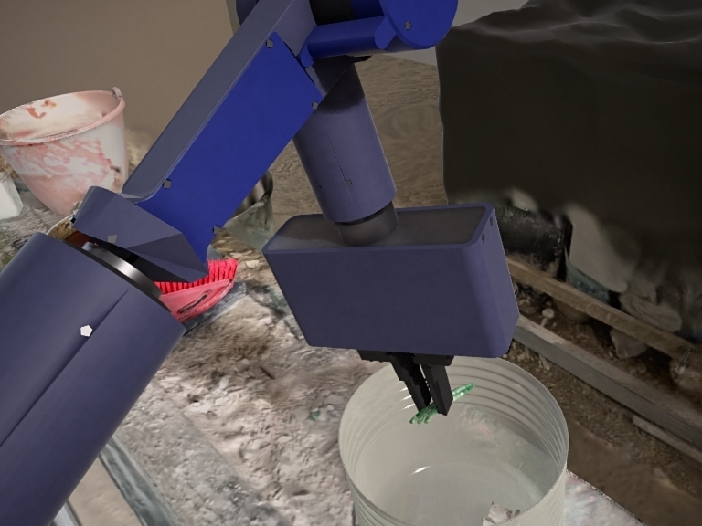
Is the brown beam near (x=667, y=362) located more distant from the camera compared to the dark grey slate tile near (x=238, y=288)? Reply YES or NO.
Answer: YES
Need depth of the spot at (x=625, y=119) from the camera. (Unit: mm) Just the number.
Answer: 1423
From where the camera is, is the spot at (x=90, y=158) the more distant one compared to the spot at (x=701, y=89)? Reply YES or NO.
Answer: NO
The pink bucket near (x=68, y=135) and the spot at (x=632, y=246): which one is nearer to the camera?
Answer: pink bucket near (x=68, y=135)
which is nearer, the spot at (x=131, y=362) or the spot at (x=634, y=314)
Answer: spot at (x=131, y=362)
